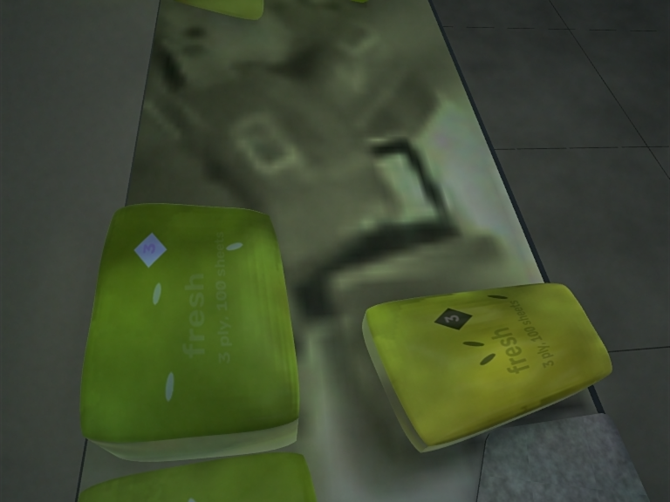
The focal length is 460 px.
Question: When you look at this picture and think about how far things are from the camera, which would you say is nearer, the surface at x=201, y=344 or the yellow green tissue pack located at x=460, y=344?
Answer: the surface at x=201, y=344

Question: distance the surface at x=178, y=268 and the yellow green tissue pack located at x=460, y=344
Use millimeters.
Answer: roughly 145 millimeters

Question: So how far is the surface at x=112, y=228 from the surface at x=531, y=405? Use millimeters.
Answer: roughly 226 millimeters

